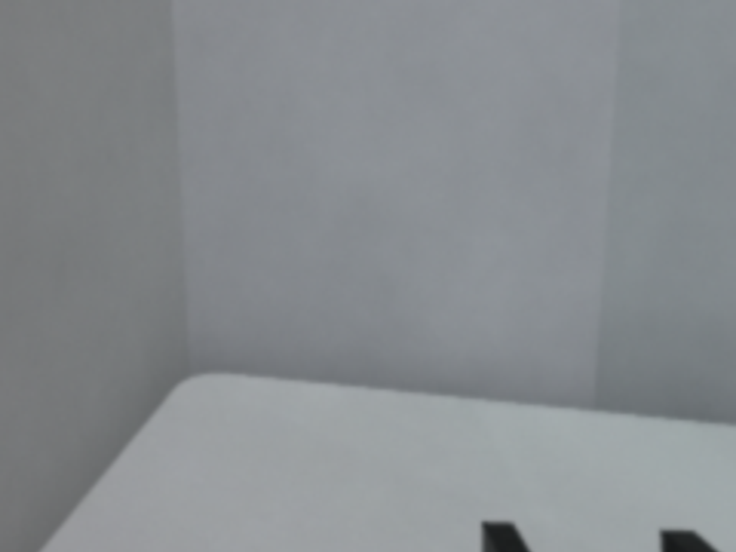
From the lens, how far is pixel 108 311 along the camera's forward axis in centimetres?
41.9

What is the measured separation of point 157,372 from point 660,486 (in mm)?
311

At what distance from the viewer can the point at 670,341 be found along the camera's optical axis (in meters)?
0.506

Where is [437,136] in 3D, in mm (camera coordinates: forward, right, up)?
(480, 43, 93)

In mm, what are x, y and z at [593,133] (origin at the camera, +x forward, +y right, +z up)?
(468, 137, 91)

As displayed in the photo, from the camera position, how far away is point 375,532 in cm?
39.3

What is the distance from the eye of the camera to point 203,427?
47.7cm

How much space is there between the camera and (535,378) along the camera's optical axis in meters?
0.526

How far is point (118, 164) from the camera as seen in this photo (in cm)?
41.3

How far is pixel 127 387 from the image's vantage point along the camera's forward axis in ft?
1.485

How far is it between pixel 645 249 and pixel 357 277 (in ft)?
0.605

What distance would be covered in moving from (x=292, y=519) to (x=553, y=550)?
0.128m

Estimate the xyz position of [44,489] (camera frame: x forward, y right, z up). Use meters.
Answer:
(0.366, -0.165, -0.106)

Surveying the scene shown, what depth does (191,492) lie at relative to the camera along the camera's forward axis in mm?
414

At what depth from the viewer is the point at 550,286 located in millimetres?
504
